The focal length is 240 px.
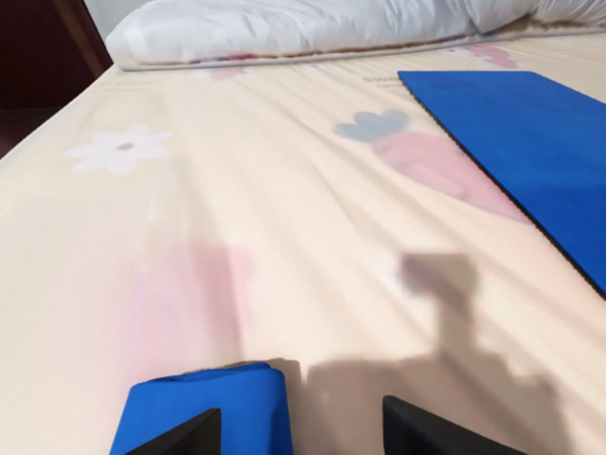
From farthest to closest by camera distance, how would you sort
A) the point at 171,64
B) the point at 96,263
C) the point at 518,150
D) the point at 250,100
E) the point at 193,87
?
the point at 171,64, the point at 193,87, the point at 250,100, the point at 518,150, the point at 96,263

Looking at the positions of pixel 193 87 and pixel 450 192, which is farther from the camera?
pixel 193 87

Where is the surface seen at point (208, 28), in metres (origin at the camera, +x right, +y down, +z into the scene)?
(-0.175, -0.367, 0.449)

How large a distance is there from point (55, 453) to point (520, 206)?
356mm

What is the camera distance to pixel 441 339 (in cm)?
14.1

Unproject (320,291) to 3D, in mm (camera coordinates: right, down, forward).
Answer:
(11, 42, 158)

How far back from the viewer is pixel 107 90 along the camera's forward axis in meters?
0.384

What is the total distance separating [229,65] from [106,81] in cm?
21.6

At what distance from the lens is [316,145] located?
290 mm

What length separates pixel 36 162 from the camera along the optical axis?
0.246m

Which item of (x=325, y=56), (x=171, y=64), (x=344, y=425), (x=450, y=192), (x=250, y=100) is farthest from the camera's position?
(x=325, y=56)

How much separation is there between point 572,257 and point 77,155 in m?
0.455

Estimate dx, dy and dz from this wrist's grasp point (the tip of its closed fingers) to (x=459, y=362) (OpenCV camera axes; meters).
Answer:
(0.086, 0.021, 0.068)

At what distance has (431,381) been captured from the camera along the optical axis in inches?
4.97

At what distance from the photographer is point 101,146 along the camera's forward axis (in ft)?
0.884

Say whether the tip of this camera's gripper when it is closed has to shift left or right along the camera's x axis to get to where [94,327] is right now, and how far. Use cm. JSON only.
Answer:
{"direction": "left", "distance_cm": 11.9}

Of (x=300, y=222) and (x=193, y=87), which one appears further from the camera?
(x=193, y=87)

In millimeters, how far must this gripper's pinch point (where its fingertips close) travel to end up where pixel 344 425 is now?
64

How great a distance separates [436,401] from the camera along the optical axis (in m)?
0.120

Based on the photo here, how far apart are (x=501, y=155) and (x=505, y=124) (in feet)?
0.307

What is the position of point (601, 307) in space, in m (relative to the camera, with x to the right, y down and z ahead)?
(0.198, 0.053, 0.160)

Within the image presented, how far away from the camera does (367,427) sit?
0.369ft

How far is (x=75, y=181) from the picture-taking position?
0.744 ft

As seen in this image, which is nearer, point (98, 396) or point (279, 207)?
point (98, 396)

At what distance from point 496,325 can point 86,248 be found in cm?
28.0

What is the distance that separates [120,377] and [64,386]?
0.085 ft

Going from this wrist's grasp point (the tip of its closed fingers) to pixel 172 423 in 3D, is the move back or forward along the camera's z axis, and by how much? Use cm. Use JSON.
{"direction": "forward", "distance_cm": 2.3}
